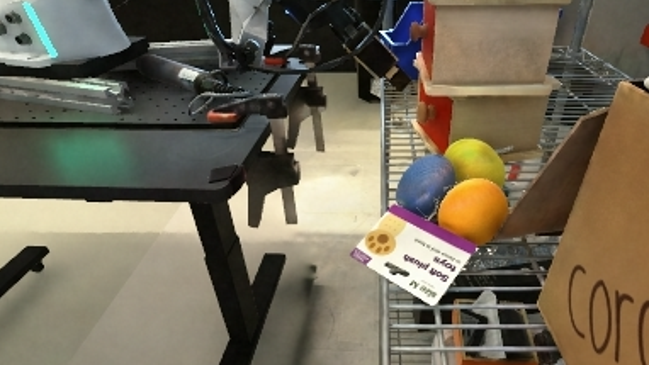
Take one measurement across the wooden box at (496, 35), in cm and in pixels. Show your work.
Real span ~ 16.6 cm
Edge pixels: (409, 35), (555, 35)
Span in pixels = 555 - 409 = 146 px
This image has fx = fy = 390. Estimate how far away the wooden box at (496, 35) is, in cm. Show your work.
Depth = focal length * real span / span in pixels = 390 * 16.6 / 146 = 44.3 cm
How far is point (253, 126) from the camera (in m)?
0.56
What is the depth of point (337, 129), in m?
2.26
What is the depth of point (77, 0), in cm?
57.9
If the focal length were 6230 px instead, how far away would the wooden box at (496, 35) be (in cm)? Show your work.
Depth = focal length * real span / span in pixels = 6230 * 16.6 / 146 = 708.3 cm
